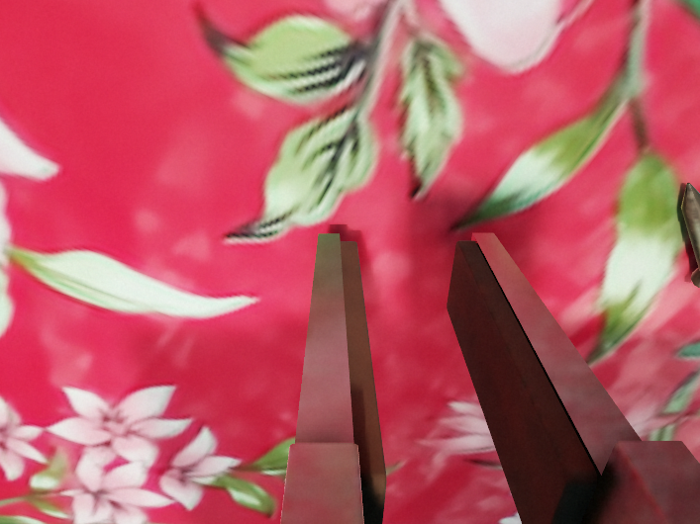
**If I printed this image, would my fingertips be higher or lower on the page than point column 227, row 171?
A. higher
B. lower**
B.

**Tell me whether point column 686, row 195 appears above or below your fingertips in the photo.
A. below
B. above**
B.

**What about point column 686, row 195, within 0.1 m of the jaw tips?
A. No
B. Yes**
B.

